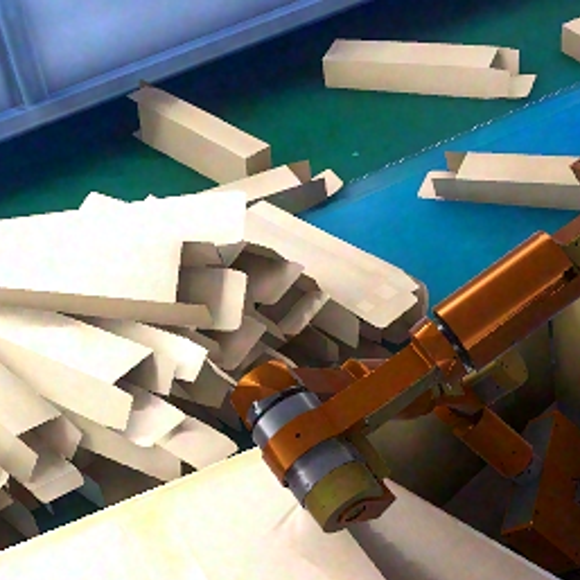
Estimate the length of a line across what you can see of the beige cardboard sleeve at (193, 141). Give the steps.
Real size: about 8.4 cm
Edges: (183, 163), (209, 112)
Size in pixels = sqrt((209 - 183)^2 + (163 - 112)^2) = 57 px
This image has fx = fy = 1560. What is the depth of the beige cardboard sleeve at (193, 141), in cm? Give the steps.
Distance = focal length * real size / size in pixels = 1560 * 8.4 / 57 = 229.9 cm
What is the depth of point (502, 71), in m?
2.306
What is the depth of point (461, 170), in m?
2.086
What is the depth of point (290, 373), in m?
1.286
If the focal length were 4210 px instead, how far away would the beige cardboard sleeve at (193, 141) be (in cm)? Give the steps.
Distance = focal length * real size / size in pixels = 4210 * 8.4 / 57 = 620.4 cm
